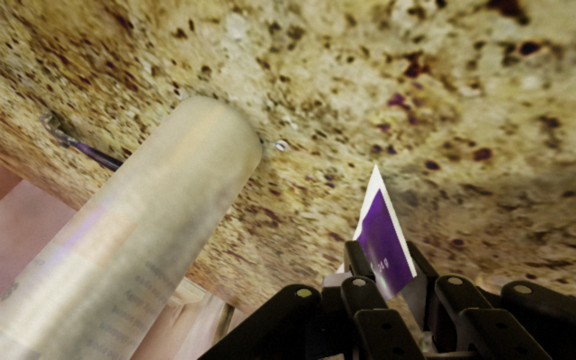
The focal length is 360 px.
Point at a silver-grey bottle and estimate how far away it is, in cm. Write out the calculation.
Pixel: (178, 186)
Endpoints: (85, 204), (175, 288)
Span in pixels = √((175 − 85)² + (288 − 204)²) = 123 px
Actual span ≈ 5.0 cm
Distance from the camera = focal length × actual span ÷ span in pixels = 360 × 5.0 ÷ 123 = 14.6 cm
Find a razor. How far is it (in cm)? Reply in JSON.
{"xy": [58, 130], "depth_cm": 28.1}
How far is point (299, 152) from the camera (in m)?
0.18
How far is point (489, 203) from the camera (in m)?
0.15
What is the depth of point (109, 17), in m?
0.16
